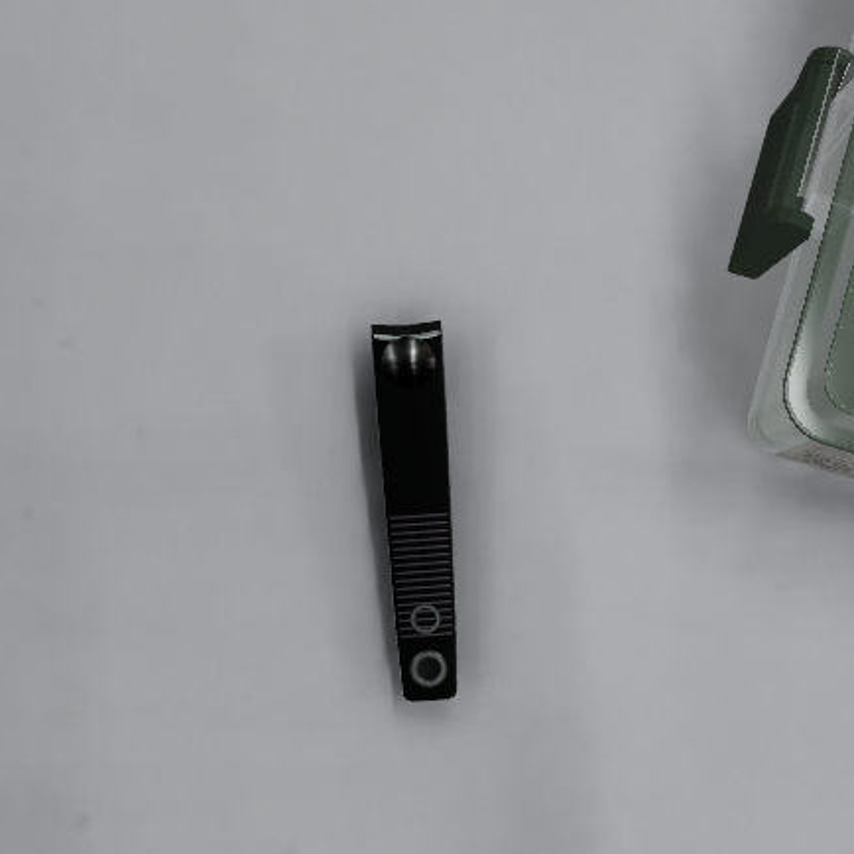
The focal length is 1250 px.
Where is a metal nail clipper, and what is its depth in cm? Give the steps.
Position in the image: (433, 616)
Endpoints: (405, 324), (430, 700)
Span in pixels = sqrt((430 - 405)^2 + (700 - 324)^2) = 377 px
Real span: about 5.6 cm
Distance = focal length * real span / span in pixels = 1250 * 5.6 / 377 = 18.6 cm
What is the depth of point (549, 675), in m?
0.19
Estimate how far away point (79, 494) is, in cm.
19.4
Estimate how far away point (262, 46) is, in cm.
20.3
